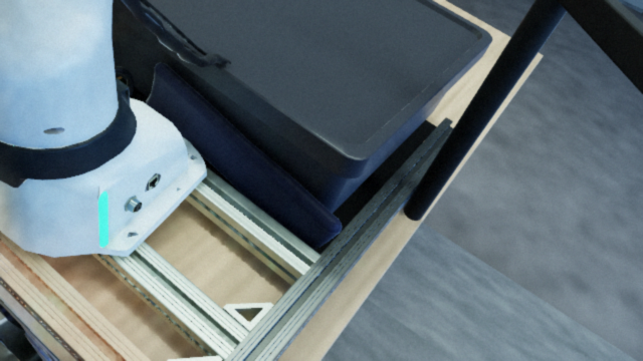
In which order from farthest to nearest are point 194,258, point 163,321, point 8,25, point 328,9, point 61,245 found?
point 328,9 → point 194,258 → point 163,321 → point 61,245 → point 8,25

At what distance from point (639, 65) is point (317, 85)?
0.985ft

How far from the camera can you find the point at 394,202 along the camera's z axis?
62.3cm

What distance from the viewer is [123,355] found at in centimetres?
41.3

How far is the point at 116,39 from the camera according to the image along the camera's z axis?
598mm

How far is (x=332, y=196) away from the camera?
1.706 feet

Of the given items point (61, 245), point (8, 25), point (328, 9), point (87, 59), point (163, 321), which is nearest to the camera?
point (8, 25)

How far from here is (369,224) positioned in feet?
1.97

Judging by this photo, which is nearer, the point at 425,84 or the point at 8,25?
the point at 8,25

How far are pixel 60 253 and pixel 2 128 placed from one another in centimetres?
15.3

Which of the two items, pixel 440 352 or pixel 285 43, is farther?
pixel 440 352

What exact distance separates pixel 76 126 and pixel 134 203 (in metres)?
0.12

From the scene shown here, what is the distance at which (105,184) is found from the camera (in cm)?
41.4

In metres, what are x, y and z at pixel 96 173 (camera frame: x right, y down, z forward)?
(-0.205, -0.006, 0.407)

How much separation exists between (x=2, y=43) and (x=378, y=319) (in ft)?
4.21

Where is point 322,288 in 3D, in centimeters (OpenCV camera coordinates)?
(0.1, 12.3, 50.8)

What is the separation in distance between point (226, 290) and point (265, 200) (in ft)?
0.39

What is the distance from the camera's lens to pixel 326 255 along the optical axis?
1.766 feet

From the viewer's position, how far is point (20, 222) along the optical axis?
0.43 meters

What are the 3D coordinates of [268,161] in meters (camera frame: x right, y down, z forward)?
(-0.062, -0.022, 0.523)

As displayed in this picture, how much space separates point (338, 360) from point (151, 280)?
3.094 feet

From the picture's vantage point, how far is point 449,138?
1.885 feet

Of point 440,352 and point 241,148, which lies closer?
point 241,148
